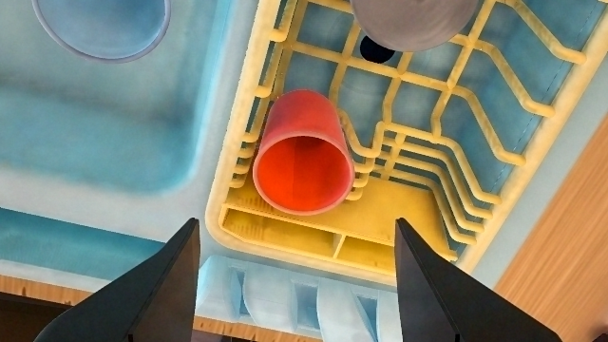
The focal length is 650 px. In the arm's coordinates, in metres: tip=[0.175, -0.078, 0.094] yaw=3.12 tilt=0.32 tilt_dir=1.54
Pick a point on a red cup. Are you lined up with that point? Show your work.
Red cup: at (292, 151)
Spot straight below the gripper: (300, 56)
Error right in the image ≈ -0.004 m
Error up in the image ≈ -0.037 m
Image right, in the arm's axes = (cos(yaw), sin(yaw)) = (cos(3.12), sin(3.12)) = (-1.000, 0.022)
Image up, in the arm's axes = (-sin(yaw), cos(yaw)) = (-0.022, -1.000)
Move = error right * image right + error up * image up = -0.004 * (-1.000, 0.022) + (-0.037) * (-0.022, -1.000) = (0.005, 0.037) m
Goal = tip + move = (0.175, -0.078) + (0.005, 0.037) = (0.180, -0.041) m
Length of the move = sqrt(0.005^2 + 0.037^2) = 0.037 m
Lined up (within 0.02 m)? 0.037 >= 0.02, so no
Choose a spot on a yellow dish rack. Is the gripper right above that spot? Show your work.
Yellow dish rack: at (370, 255)
Spot straight below the gripper: (300, 56)
Error right in the image ≈ 0.035 m
Error up in the image ≈ -0.081 m
Image right, in the arm's axes = (cos(yaw), sin(yaw)) = (cos(3.12), sin(3.12)) = (-1.000, 0.022)
Image up, in the arm's axes = (-sin(yaw), cos(yaw)) = (-0.022, -1.000)
Move = error right * image right + error up * image up = 0.035 * (-1.000, 0.022) + (-0.081) * (-0.022, -1.000) = (-0.033, 0.082) m
Goal = tip + move = (0.175, -0.078) + (-0.033, 0.082) = (0.142, 0.004) m
Length of the move = sqrt((-0.033)^2 + 0.082^2) = 0.088 m
Lined up (within 0.02 m)? 0.088 >= 0.02, so no
